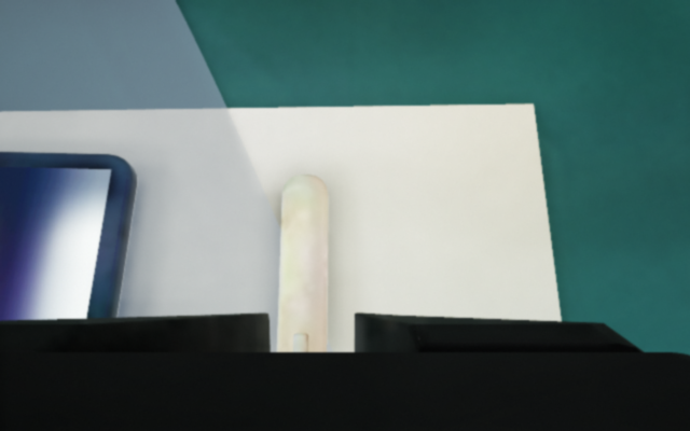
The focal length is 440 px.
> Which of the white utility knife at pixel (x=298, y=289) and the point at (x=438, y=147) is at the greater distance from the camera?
the point at (x=438, y=147)
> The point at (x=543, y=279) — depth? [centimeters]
16.5 centimeters
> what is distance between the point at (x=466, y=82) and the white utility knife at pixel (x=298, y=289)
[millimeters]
112 millimeters
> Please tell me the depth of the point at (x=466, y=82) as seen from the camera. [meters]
0.188 meters
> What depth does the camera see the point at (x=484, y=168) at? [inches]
6.9 inches
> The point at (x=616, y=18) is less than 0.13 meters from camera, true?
no
